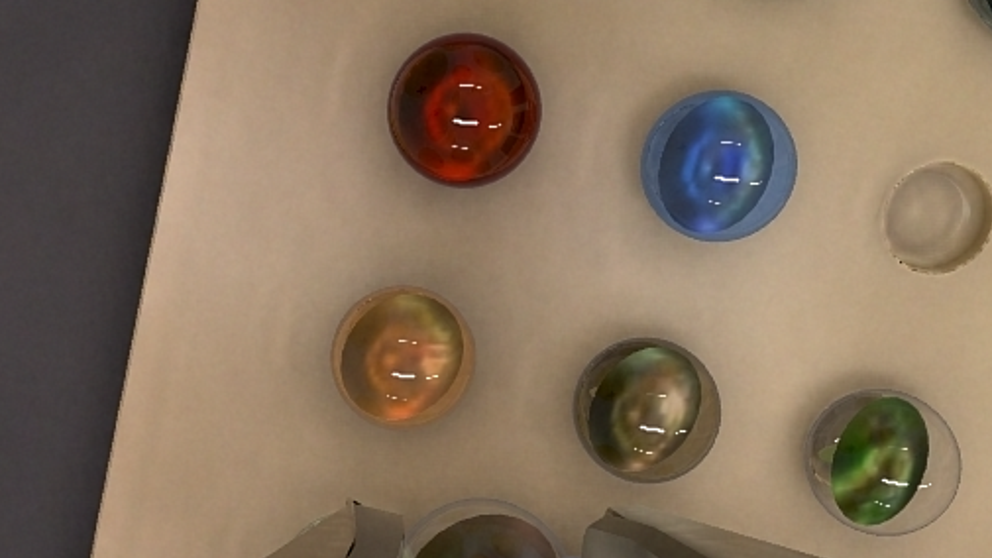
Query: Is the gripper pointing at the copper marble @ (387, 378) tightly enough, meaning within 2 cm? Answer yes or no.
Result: Yes
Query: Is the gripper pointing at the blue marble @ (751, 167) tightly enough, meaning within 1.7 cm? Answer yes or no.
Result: No
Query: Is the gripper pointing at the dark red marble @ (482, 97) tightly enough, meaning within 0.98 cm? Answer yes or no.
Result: No
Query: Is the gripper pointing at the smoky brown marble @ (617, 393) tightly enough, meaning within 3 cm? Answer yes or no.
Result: Yes
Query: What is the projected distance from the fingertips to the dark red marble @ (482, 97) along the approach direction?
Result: 2.5 cm
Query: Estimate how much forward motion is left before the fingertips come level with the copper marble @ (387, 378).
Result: 1.5 cm
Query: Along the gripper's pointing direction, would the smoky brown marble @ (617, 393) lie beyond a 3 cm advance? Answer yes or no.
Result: No
